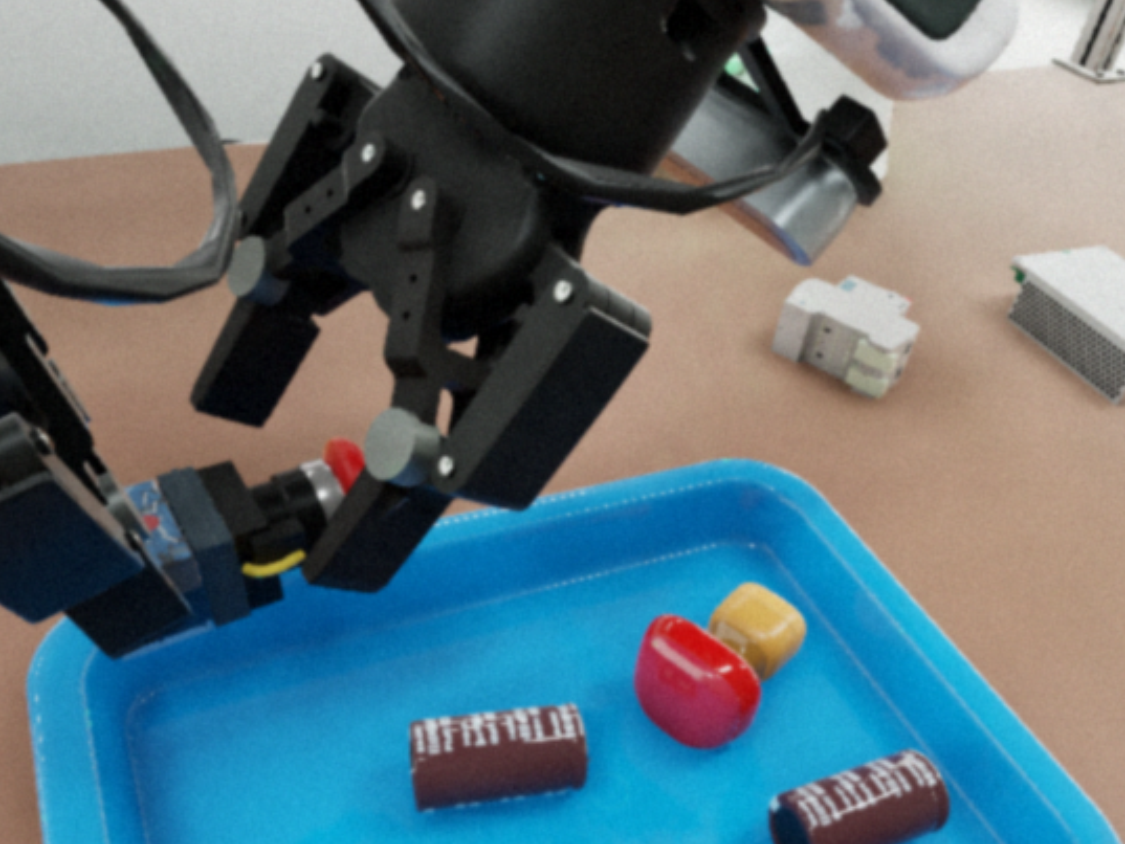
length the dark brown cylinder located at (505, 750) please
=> roughly 6.1 cm
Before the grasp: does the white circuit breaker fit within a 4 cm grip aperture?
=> no
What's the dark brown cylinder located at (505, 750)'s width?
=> roughly 3.2 cm
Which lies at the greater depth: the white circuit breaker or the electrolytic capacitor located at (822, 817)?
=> the white circuit breaker
